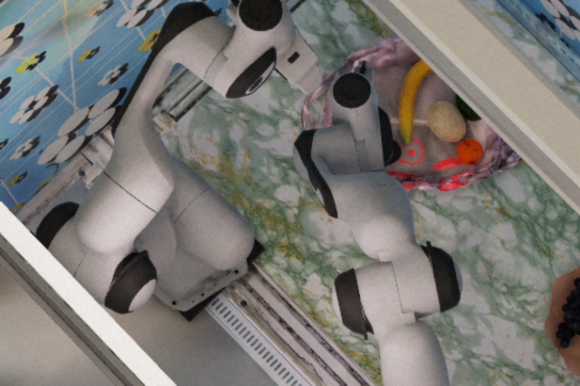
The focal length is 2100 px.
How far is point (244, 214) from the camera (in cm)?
408.5
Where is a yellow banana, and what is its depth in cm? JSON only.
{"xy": [411, 80], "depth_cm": 409.8}
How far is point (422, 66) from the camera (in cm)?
410.4
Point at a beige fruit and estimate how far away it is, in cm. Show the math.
Location: (437, 118)
Opposite edges: (436, 102), (456, 141)
Size in pixels = √((456 − 436)² + (141 − 102)²) = 44 px
Real size ≈ 8.5 cm
Distance from the camera = focal length × real size ÷ size in pixels = 2100 × 8.5 ÷ 44 = 405.7 cm
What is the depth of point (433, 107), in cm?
406.8
